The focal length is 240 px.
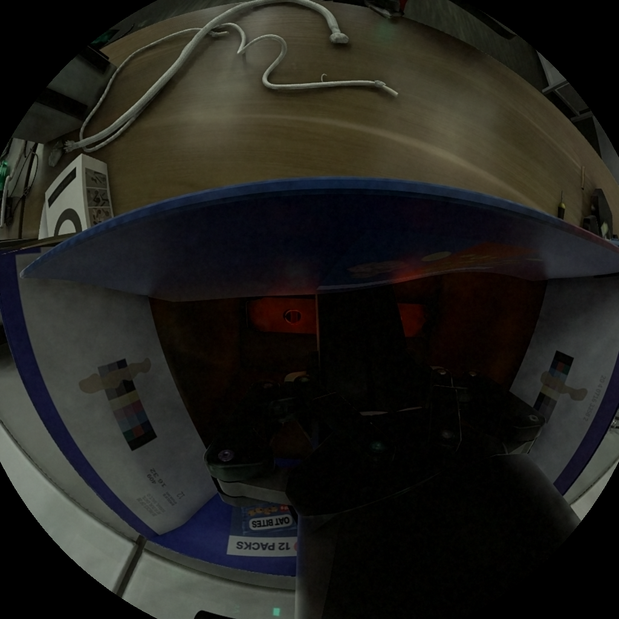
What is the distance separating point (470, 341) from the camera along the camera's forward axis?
18.5cm

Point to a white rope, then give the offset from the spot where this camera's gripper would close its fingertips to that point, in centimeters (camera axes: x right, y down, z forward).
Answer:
(153, 91), offset (-25.4, -33.9, 1.0)

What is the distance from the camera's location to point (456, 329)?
0.212 meters

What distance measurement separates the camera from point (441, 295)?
0.820 feet

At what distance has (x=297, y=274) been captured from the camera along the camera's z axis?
0.227ft

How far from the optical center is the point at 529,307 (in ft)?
0.383

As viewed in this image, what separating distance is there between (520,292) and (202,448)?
0.766ft

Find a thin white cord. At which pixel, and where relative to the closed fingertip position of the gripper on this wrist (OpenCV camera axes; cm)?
(283,52), offset (-6.8, -34.6, -0.2)

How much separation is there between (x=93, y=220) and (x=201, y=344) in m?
0.237

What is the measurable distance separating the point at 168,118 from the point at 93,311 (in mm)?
310

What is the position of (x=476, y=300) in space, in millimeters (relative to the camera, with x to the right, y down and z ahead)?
(155, -9, 182)

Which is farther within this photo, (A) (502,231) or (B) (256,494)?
(B) (256,494)

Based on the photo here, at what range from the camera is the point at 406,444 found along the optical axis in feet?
0.230

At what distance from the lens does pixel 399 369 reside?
15.5cm

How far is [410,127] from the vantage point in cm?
20.8

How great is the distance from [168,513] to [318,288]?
0.468 feet

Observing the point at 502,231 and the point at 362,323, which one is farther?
the point at 362,323

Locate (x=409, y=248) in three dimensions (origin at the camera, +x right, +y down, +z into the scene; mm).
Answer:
(22, -13, 47)

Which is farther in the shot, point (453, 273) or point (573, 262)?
point (453, 273)
